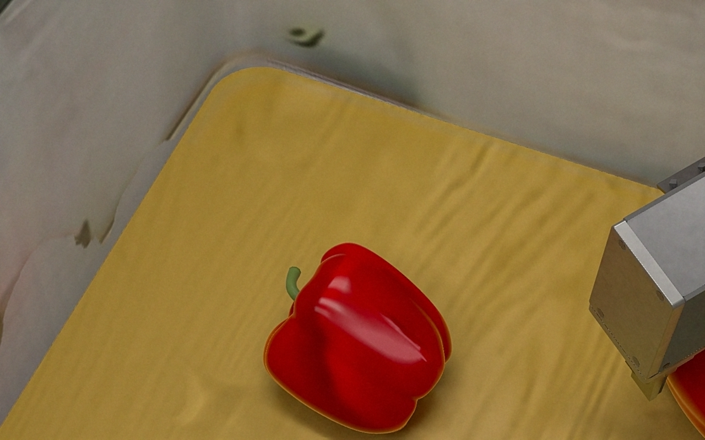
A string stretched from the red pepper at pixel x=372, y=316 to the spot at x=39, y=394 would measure 18.1 centimetres.
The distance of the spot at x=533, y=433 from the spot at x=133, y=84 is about 27.1 centimetres.
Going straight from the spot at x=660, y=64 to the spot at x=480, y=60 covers 10.5 centimetres.
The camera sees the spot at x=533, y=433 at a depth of 112.9 centimetres.
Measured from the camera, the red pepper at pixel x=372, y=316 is 107.9 centimetres away.
